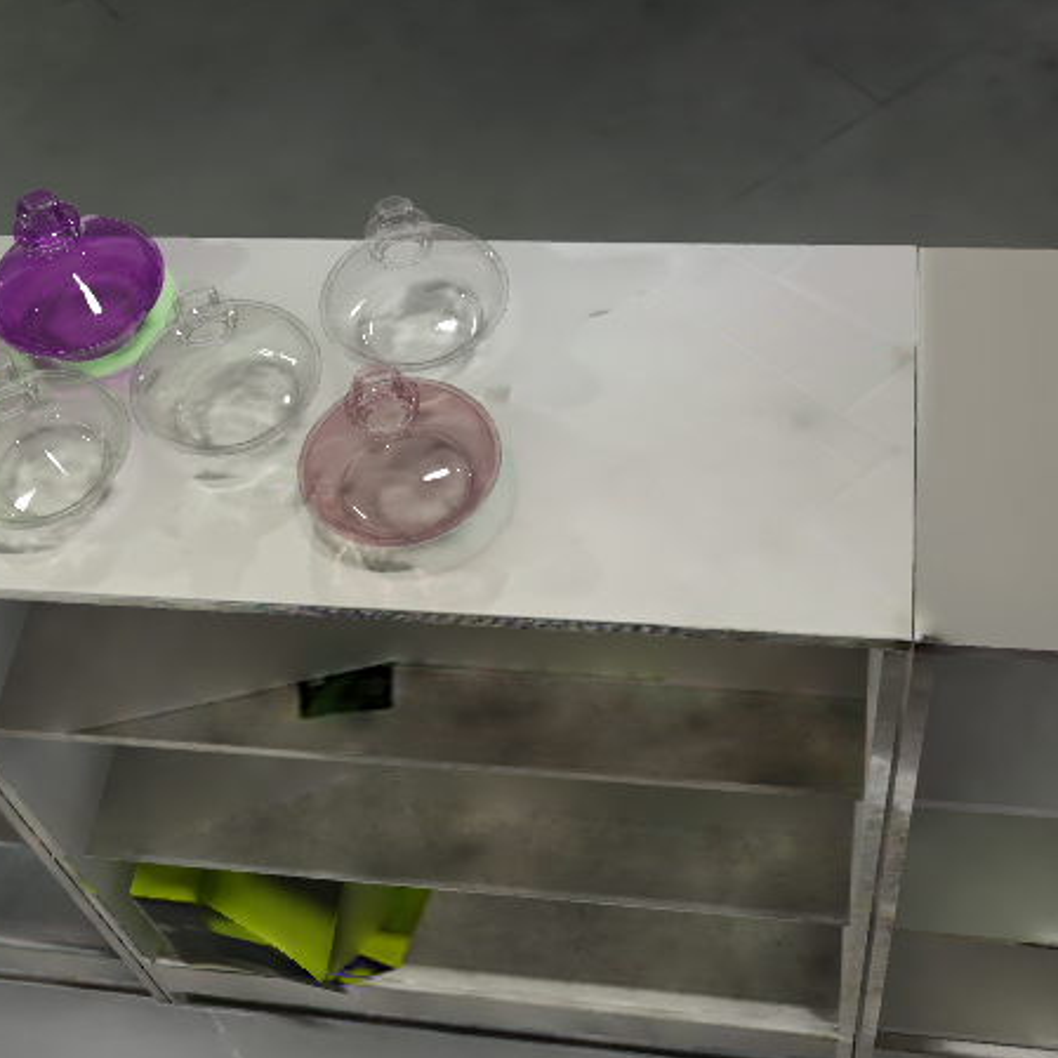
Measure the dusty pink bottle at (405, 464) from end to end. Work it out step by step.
Physical size ≈ 14.0 cm
Endpoints: (309, 432), (489, 493)
Size in pixels = √((489 − 309)² + (493 − 432)²) = 190 px
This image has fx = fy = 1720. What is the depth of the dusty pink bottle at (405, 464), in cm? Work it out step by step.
Depth = focal length × physical size ÷ size in pixels = 1720 × 14.0 ÷ 190 = 126.7 cm
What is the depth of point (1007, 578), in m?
1.15
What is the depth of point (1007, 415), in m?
1.22
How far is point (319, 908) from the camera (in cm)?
190.8
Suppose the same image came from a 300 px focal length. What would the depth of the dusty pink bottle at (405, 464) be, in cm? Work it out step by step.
Depth = focal length × physical size ÷ size in pixels = 300 × 14.0 ÷ 190 = 22.1 cm
